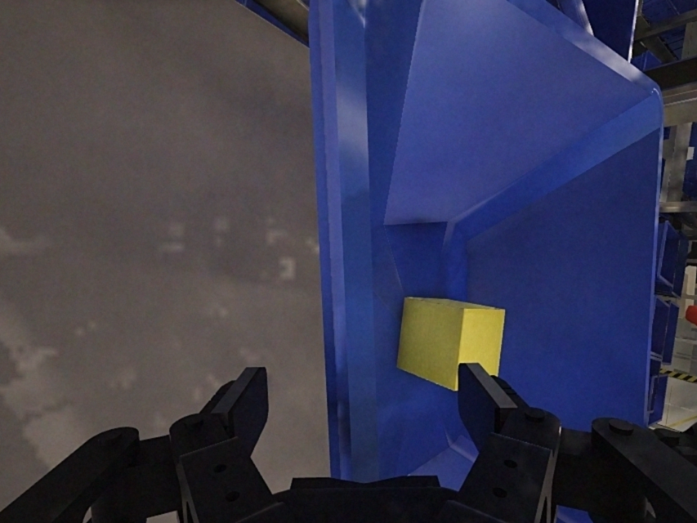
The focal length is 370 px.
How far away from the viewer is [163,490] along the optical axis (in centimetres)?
9.2

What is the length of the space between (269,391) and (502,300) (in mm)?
255

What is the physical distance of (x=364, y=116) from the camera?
0.108 meters

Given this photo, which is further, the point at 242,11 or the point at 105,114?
the point at 242,11

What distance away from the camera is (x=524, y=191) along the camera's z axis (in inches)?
12.93

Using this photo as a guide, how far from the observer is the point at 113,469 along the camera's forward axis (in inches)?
3.29

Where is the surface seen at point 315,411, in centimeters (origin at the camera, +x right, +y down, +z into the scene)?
(-3.8, 17.4, 42.5)

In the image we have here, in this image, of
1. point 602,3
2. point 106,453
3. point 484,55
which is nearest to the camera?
point 106,453

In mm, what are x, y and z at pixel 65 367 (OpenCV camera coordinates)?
(-212, 79, 278)

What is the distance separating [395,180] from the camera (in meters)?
0.235

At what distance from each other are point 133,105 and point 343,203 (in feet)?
0.891

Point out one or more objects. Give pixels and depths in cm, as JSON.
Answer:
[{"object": "yellow block", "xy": [432, 340], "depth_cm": 27.8}]

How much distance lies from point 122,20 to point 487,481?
368mm

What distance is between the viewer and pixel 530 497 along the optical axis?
0.062 m

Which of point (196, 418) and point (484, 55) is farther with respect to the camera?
point (484, 55)

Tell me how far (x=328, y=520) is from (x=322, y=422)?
15.56 inches

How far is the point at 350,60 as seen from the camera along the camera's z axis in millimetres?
103

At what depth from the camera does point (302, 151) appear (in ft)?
1.270
